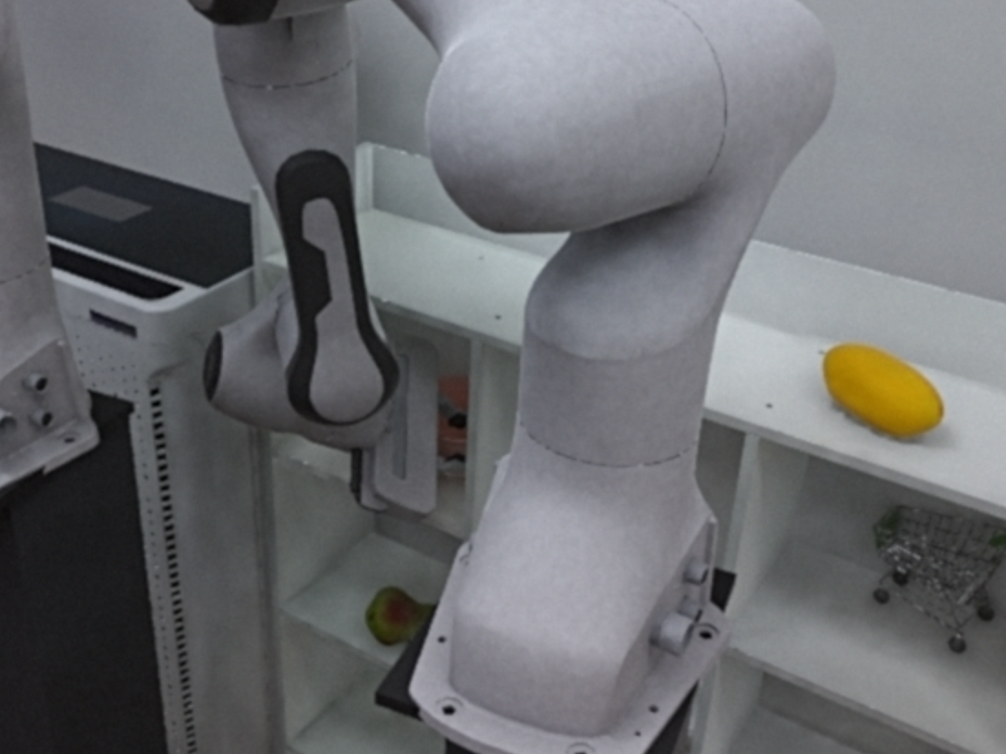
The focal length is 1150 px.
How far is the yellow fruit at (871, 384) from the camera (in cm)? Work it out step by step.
Actual span ≈ 10.9 cm
Edges: (823, 357), (939, 423)
Apparent span = √((939 − 823)² + (423 − 357)²) = 133 px
Distance from the camera = focal length × actual span / apparent span = 1150 × 10.9 / 133 = 94.2 cm
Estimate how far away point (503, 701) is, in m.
0.646
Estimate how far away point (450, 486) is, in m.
1.287
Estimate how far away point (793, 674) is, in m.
1.047
